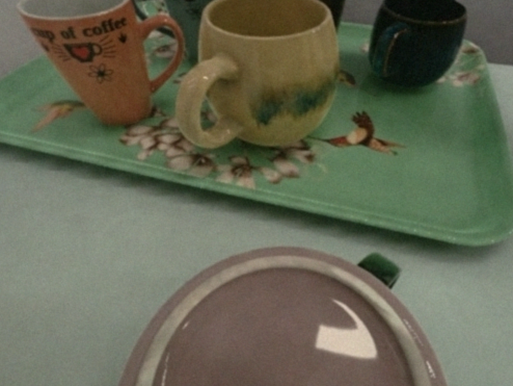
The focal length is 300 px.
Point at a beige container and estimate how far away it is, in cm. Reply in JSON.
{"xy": [287, 53], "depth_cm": 18.0}
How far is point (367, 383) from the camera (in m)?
0.07
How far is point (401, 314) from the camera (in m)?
0.08
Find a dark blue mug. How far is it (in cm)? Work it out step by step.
Location: (411, 65)
Edge pixels: (369, 35), (459, 48)
Span in pixels = √((459 − 369)² + (48 − 35)²) = 91 px
True span ≈ 8.4 cm
Depth = focal length × true span / span in pixels = 300 × 8.4 / 91 = 27.7 cm
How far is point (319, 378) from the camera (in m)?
0.08
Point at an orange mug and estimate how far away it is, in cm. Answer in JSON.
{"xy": [103, 40], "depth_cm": 20.6}
